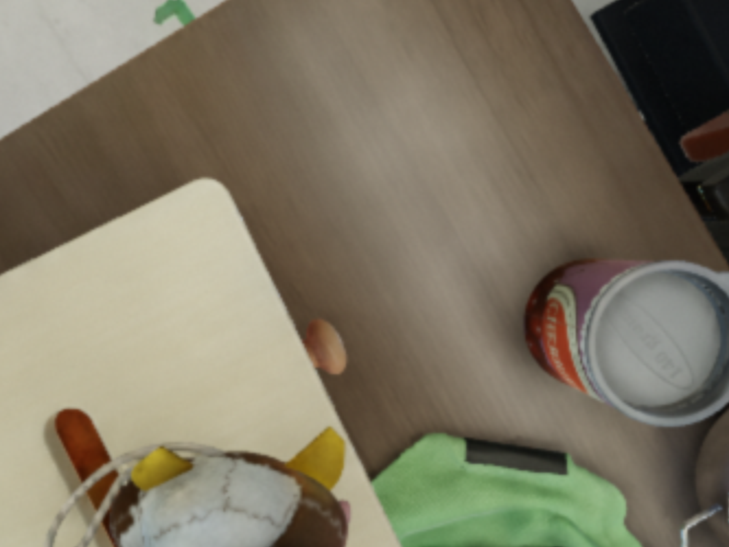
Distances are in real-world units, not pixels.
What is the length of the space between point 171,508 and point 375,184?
0.200m

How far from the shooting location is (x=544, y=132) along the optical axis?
0.957 ft

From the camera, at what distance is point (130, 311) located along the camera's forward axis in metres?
0.154

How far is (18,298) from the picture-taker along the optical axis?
0.485 feet

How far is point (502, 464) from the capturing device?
0.948 feet

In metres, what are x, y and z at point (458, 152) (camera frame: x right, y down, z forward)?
(0.043, -0.060, 0.284)

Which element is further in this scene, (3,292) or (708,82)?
(708,82)

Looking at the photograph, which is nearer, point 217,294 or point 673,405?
point 217,294

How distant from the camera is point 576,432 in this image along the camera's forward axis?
0.304 meters

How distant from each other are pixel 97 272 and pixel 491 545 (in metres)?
0.240

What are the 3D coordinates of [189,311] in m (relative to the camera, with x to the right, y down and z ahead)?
(-0.053, 0.011, 0.158)

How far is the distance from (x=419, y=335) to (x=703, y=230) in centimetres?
14.9

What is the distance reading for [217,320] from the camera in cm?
15.9

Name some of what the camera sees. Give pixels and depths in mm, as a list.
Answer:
- cherry can (570,283): 269 mm

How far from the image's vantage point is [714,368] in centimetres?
26.1

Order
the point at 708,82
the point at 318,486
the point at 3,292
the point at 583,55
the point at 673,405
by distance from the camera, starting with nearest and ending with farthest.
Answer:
the point at 318,486 < the point at 3,292 < the point at 673,405 < the point at 583,55 < the point at 708,82

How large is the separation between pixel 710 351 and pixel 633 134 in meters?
0.108

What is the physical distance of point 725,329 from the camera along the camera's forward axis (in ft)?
0.848
